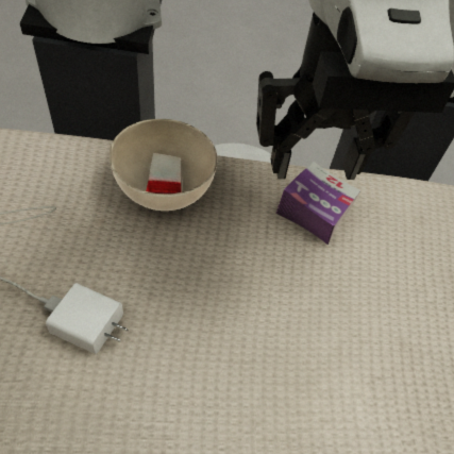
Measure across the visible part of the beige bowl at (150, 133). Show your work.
Actual size ≈ 11.4 cm
Edges: (110, 164), (216, 164)
Size in the image = 216 - 110 = 106 px
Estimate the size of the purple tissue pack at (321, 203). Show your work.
Actual size ≈ 7.2 cm
Edges: (289, 184), (343, 217)
Size in the image = √((343 - 289)² + (217 - 184)²) = 63 px
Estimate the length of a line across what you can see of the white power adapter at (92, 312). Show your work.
Actual size ≈ 5.2 cm
Edges: (77, 346), (101, 294)
Size in the image = √((101 - 77)² + (346 - 294)²) = 57 px
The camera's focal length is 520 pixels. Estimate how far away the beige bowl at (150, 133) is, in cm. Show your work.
Depth = focal length × actual size / size in the image = 520 × 11.4 / 106 = 55.9 cm
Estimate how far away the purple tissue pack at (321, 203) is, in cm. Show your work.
Depth = focal length × actual size / size in the image = 520 × 7.2 / 63 = 59.4 cm
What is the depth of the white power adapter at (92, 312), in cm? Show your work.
Depth = focal length × actual size / size in the image = 520 × 5.2 / 57 = 47.4 cm
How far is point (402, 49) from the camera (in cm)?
31.2
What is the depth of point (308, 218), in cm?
58.8
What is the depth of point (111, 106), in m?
0.80
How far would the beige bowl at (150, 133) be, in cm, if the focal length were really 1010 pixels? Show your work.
Depth = focal length × actual size / size in the image = 1010 × 11.4 / 106 = 108.6 cm
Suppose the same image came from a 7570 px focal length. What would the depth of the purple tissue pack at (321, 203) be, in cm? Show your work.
Depth = focal length × actual size / size in the image = 7570 × 7.2 / 63 = 865.1 cm
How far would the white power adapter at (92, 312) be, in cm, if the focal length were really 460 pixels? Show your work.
Depth = focal length × actual size / size in the image = 460 × 5.2 / 57 = 42.0 cm
